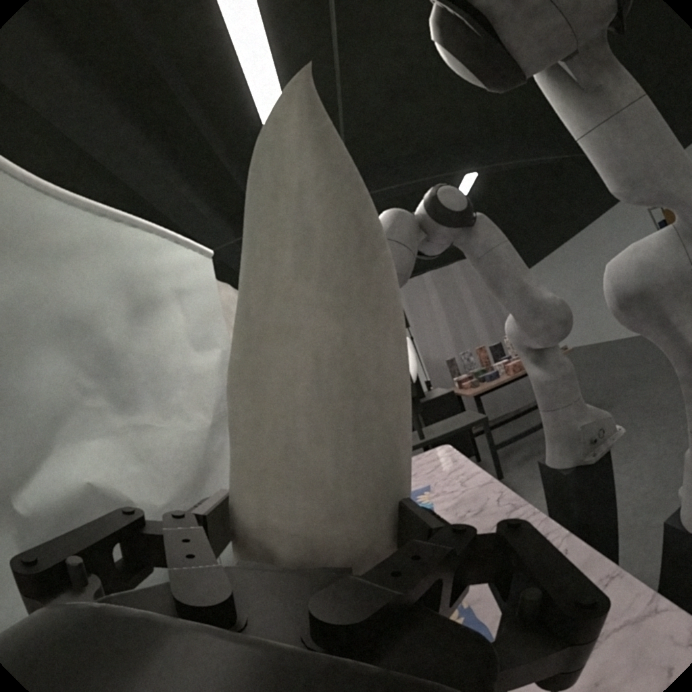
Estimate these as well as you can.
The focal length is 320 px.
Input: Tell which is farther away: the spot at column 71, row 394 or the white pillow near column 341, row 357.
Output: The spot at column 71, row 394
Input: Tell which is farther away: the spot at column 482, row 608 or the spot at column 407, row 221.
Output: The spot at column 407, row 221
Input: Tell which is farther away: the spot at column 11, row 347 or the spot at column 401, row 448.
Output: The spot at column 11, row 347
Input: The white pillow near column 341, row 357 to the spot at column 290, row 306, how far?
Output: 24 mm
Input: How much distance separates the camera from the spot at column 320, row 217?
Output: 112 mm
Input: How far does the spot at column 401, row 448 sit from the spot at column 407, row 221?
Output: 587 mm
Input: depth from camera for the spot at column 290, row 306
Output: 108 mm
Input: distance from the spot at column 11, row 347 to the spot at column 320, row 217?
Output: 742 mm
